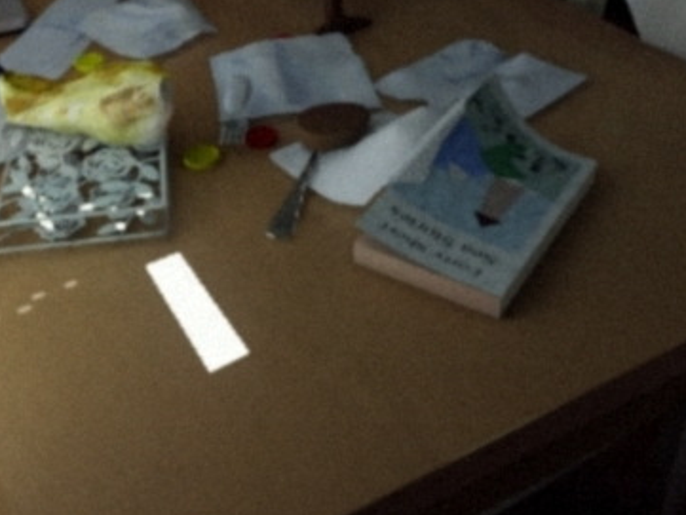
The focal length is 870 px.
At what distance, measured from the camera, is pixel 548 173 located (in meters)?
0.744

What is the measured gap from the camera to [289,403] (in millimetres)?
592

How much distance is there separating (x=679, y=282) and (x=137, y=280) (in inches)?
16.36

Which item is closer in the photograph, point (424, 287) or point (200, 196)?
point (424, 287)

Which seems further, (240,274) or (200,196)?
(200,196)

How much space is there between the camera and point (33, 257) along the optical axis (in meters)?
0.712

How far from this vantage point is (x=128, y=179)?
782 millimetres

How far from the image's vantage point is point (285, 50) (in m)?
0.947

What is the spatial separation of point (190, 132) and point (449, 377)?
1.282ft

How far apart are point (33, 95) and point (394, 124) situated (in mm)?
341

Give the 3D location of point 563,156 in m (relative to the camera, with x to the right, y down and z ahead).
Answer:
(0.189, -0.087, 0.763)

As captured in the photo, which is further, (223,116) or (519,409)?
(223,116)

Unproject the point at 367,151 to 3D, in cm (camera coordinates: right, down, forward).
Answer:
(2.1, -9.3, 75.6)

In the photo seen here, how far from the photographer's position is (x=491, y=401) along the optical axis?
59.1cm

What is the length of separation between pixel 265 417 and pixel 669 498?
84.0cm

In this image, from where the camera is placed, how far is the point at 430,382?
0.604 m

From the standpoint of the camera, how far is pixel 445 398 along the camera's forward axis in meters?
0.594
